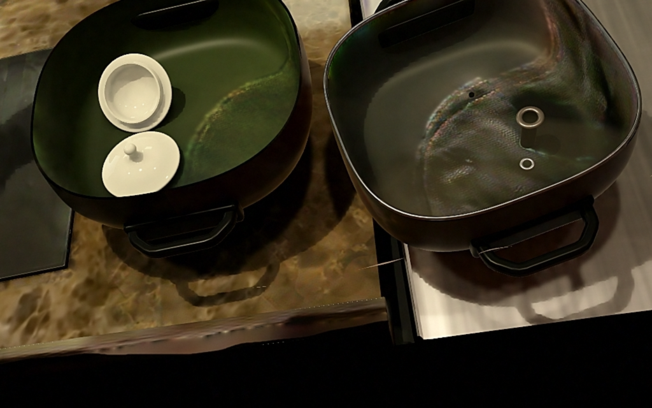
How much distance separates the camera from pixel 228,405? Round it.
96 centimeters.
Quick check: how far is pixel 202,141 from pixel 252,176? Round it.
Close to 15 centimeters.
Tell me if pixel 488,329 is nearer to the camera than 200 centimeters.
yes
